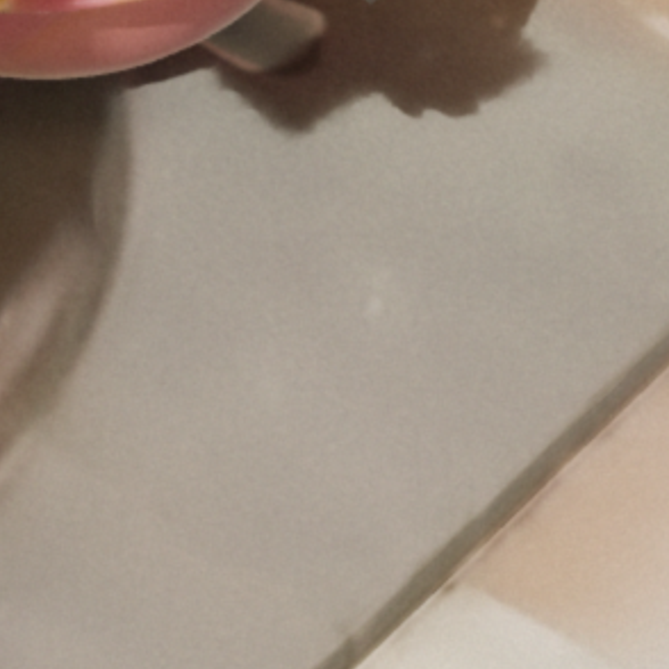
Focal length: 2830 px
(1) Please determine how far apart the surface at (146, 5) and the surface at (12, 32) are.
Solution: ~4.8 centimeters
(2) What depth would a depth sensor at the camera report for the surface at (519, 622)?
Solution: ~86.8 centimeters
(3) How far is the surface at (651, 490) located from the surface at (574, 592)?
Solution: ~5.2 centimeters
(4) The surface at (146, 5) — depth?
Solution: ~97.7 centimeters
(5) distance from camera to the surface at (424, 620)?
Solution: ~86.9 centimeters
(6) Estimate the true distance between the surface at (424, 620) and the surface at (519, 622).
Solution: ~2.9 centimeters
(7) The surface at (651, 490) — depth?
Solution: ~90.9 centimeters
